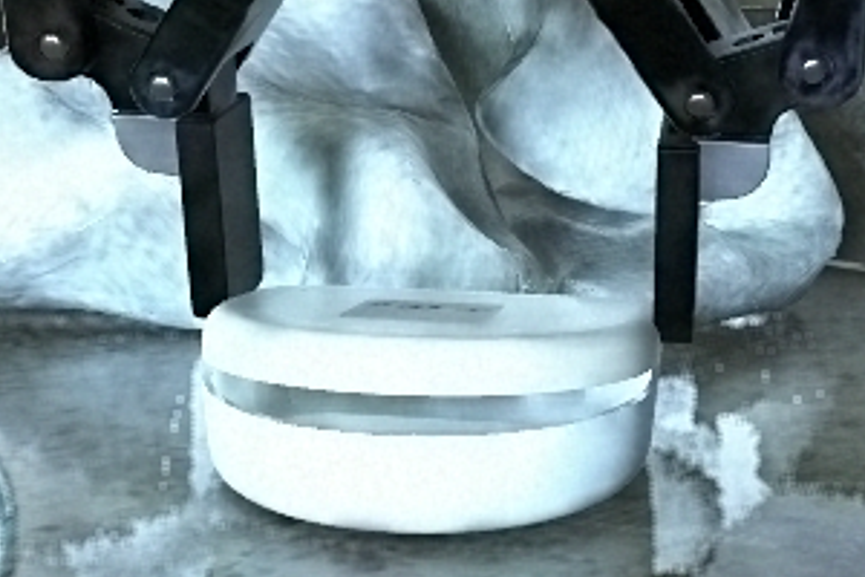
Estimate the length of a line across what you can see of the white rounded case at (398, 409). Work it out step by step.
True size ≈ 7.4 cm
Edge pixels: (205, 401), (653, 421)
Apparent size = sqrt((653 - 205)^2 + (421 - 401)^2) = 448 px
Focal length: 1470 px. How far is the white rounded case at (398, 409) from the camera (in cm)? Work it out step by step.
Depth = focal length * true size / apparent size = 1470 * 7.4 / 448 = 24.3 cm
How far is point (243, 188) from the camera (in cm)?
26.8
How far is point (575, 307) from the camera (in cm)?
26.7
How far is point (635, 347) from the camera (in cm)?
24.3
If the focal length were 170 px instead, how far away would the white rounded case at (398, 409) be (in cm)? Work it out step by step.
Depth = focal length * true size / apparent size = 170 * 7.4 / 448 = 2.8 cm
